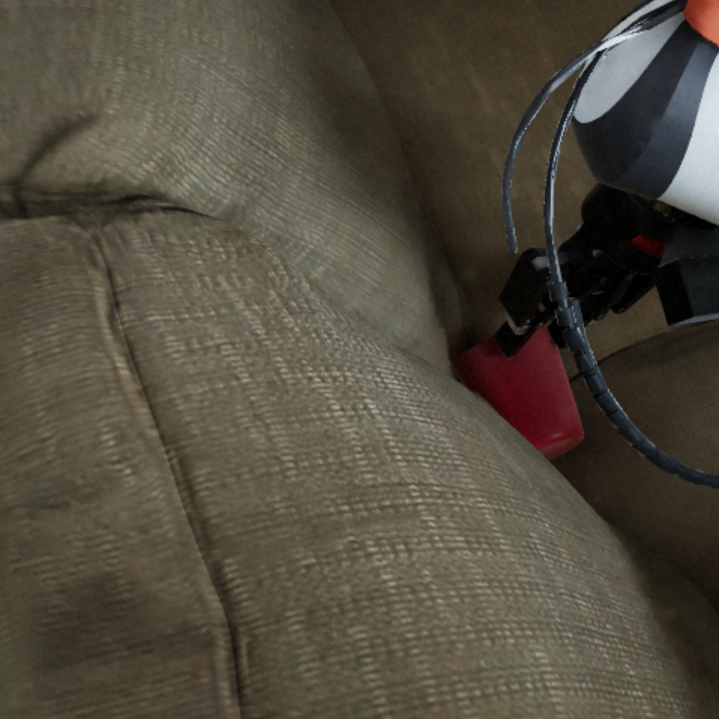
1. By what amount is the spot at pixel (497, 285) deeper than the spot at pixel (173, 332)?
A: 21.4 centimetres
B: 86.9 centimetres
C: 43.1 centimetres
C: 43.1 centimetres
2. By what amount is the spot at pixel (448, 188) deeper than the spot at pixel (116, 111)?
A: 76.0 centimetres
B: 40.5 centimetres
B: 40.5 centimetres
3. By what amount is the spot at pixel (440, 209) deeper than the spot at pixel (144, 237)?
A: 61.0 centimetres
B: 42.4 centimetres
B: 42.4 centimetres
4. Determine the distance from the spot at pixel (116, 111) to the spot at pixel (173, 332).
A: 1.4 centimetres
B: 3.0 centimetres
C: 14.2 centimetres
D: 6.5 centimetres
C: 14.2 centimetres
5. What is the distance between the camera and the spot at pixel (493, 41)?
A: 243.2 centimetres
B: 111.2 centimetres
B: 111.2 centimetres
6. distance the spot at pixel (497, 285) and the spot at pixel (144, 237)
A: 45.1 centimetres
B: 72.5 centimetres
A: 45.1 centimetres
